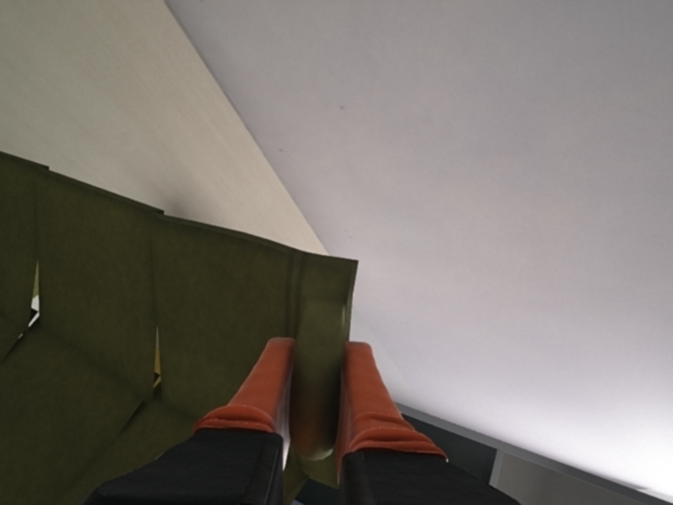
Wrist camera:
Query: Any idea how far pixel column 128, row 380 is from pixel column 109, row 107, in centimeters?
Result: roughly 33.1 cm
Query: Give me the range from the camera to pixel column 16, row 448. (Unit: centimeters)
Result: roughly 18.2 cm
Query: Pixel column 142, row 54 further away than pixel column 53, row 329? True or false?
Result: true
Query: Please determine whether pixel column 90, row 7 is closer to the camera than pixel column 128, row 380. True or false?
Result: false
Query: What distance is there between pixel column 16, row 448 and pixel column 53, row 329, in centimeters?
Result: roughly 5.2 cm
